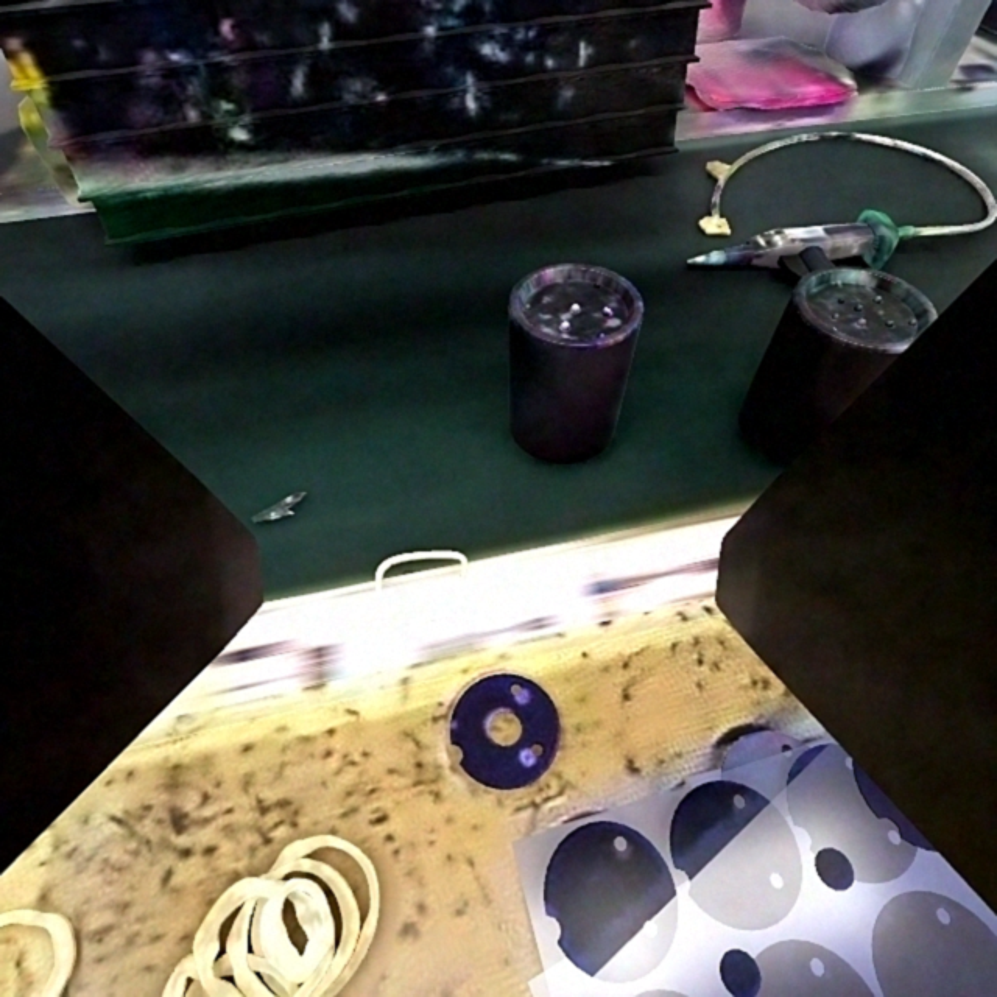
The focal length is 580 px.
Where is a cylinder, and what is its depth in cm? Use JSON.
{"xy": [583, 360], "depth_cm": 29.9}
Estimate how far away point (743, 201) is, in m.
0.56
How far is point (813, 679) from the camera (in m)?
0.07
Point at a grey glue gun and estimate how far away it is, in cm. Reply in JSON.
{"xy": [838, 239], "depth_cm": 47.9}
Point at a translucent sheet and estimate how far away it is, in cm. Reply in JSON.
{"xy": [670, 832], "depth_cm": 22.1}
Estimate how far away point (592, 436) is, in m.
0.35
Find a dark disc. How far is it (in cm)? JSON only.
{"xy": [522, 770], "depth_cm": 24.2}
